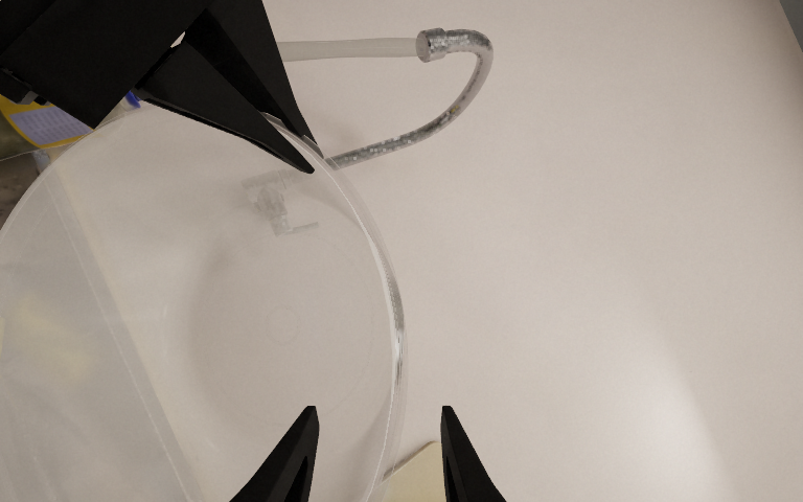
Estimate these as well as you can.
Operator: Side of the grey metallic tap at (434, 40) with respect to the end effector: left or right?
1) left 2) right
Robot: 2
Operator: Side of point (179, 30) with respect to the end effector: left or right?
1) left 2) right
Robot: 1
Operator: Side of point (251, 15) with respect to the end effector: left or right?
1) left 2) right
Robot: 1
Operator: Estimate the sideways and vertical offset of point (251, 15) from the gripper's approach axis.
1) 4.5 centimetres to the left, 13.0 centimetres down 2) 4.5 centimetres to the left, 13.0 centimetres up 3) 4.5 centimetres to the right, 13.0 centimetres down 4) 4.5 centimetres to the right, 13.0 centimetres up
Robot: 2
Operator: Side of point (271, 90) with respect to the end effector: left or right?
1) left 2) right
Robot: 1
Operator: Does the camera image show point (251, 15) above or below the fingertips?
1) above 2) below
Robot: 1
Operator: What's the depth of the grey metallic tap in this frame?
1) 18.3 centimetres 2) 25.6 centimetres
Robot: 2
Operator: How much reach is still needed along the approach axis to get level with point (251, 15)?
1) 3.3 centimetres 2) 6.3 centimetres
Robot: 2
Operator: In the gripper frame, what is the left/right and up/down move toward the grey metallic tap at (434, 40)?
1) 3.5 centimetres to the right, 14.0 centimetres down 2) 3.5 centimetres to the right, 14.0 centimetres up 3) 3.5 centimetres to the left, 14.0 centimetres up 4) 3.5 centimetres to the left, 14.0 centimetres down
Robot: 2
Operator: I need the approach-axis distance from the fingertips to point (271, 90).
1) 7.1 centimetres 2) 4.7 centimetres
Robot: 1
